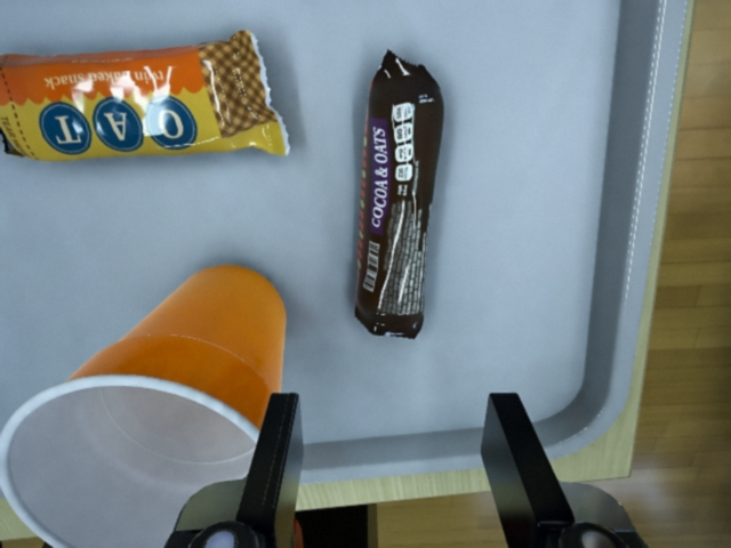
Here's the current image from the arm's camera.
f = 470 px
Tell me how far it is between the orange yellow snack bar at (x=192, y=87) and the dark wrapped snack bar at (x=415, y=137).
9.2 centimetres.
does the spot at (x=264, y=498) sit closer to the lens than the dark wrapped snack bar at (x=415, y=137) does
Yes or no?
Yes.
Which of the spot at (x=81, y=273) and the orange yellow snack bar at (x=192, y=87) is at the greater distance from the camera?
The spot at (x=81, y=273).
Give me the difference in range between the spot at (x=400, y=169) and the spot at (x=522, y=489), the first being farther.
10.6 centimetres.
